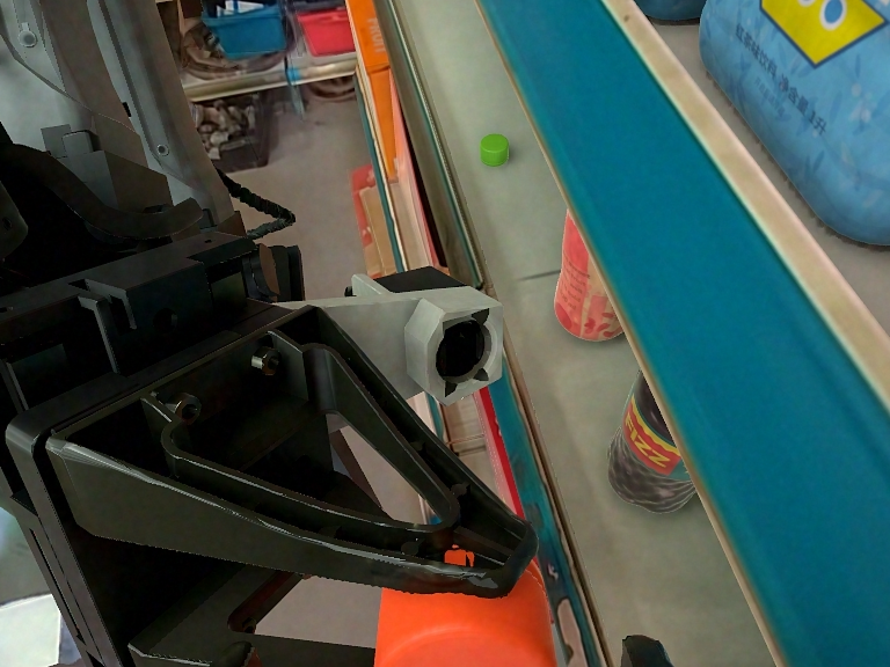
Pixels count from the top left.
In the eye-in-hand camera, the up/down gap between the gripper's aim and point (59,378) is 3.0cm up.
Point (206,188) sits 33.7cm from the camera.
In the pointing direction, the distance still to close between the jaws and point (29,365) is 3.3cm.
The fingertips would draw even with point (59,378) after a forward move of 3.6cm.
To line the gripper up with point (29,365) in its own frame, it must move 3.4cm up.
